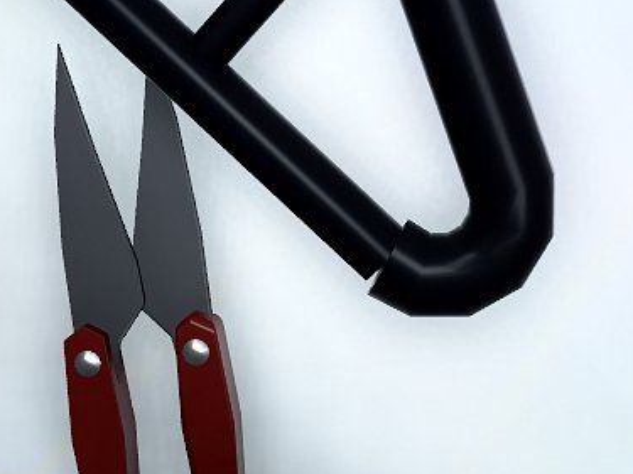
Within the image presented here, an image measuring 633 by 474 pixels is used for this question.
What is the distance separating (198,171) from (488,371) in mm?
59

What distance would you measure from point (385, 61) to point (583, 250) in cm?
4.6

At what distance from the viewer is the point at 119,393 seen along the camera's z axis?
0.19m

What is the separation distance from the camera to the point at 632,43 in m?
0.20

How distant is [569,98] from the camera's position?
20.0 cm

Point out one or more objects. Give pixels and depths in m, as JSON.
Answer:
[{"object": "small red thread scissors", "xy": [119, 284], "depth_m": 0.192}]

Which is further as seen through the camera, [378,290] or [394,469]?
[394,469]

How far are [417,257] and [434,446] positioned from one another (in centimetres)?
4.2

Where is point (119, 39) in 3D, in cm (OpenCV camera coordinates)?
(-2.9, -2.9, 17.7)

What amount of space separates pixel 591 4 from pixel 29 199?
0.319 feet

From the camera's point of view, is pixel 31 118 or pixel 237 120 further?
pixel 31 118

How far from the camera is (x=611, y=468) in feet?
0.69

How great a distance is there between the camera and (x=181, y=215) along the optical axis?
0.627 ft

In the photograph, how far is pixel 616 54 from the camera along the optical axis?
198 millimetres

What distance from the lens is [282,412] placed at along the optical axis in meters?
0.20

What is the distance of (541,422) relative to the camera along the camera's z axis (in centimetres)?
20.6

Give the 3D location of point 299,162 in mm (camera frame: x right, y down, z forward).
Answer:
(-2, -11, 177)
